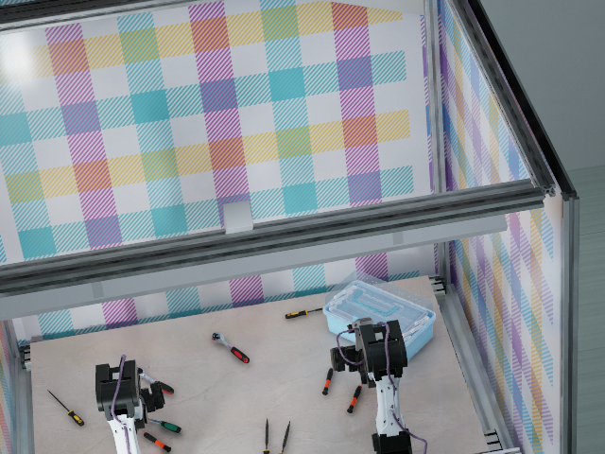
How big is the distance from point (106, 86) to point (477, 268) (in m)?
1.045

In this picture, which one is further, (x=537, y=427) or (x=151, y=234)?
(x=151, y=234)

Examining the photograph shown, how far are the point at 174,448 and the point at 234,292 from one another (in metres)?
0.588

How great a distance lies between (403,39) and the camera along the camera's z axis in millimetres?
4197

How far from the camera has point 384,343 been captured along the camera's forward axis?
373.3cm

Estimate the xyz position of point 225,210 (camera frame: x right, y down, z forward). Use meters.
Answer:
(-0.149, -0.032, 3.206)

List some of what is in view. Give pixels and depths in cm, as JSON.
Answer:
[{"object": "wrench", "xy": [235, 352], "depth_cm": 436.9}]

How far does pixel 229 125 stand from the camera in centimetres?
425.8

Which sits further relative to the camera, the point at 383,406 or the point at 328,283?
the point at 328,283

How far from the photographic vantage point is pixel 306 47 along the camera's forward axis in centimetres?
416.7

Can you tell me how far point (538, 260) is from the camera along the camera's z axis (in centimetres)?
349.6

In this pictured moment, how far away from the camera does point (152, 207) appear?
4362 millimetres

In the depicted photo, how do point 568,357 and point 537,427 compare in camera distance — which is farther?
point 537,427

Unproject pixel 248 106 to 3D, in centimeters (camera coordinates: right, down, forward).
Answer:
(-13.9, -30.7, 423.5)

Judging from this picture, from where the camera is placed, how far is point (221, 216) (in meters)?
4.412

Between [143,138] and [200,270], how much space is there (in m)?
1.128

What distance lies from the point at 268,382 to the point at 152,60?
2.886 ft

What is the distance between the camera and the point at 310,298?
14.917 ft
